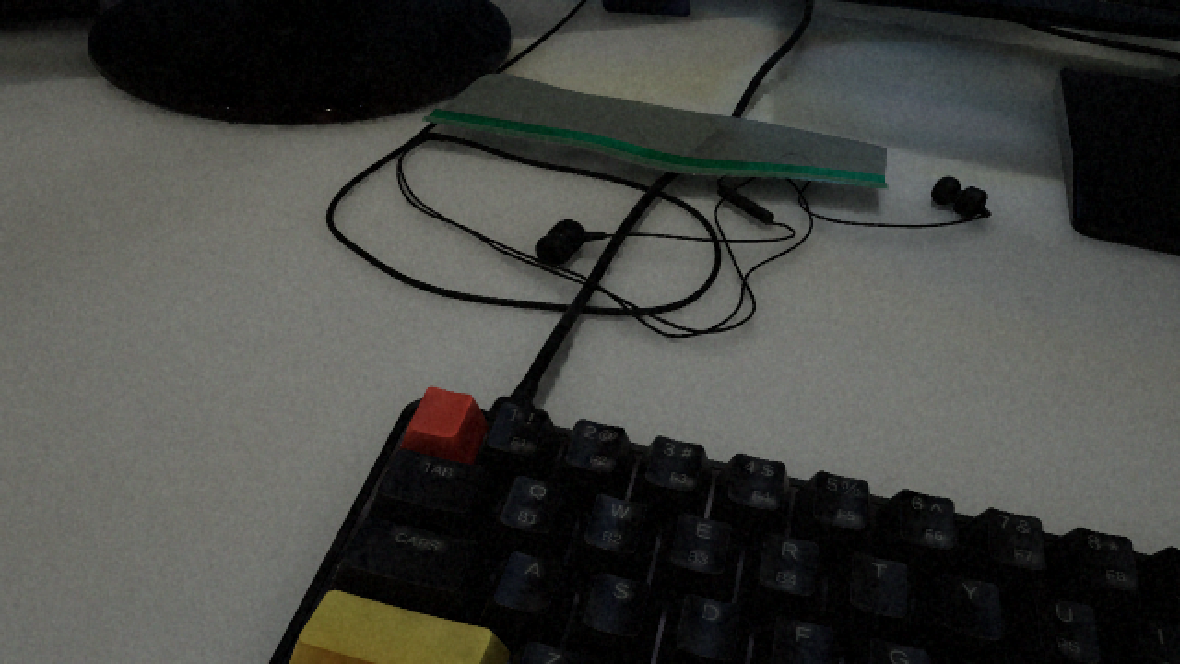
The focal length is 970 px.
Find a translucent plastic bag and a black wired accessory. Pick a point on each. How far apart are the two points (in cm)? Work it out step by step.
Translucent plastic bag: at (600, 128), depth ≈ 43.2 cm
Black wired accessory: at (952, 190), depth ≈ 40.6 cm
Offset in the image plane ≈ 15.0 cm
Depth offset = 43.2 − 40.6 = 2.6 cm
Distance = √(offset in the image plane² + depth offset²) = √(15.0² + 2.6²) = 15.2 cm
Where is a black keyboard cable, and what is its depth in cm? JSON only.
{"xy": [526, 391], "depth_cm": 27.1}
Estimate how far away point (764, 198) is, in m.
0.410
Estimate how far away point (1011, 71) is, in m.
0.546
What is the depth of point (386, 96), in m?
0.446
